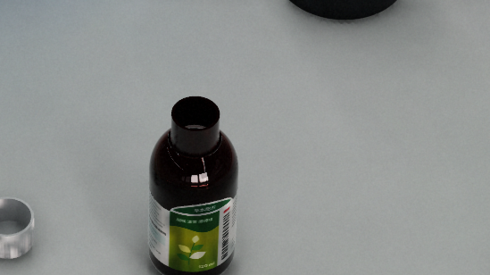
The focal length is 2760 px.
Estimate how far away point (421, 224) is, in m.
1.557
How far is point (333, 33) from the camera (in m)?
1.657
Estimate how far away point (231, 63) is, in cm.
163.9
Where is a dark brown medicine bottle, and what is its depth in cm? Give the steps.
Location: (186, 219)
Endpoints: (148, 188), (238, 191)
Apparent size = sqrt((238 - 148)^2 + (191 - 188)^2) = 90 px
Physical size ≈ 4.8 cm
Distance = focal length * physical size / apparent size = 2760 * 4.8 / 90 = 147.2 cm
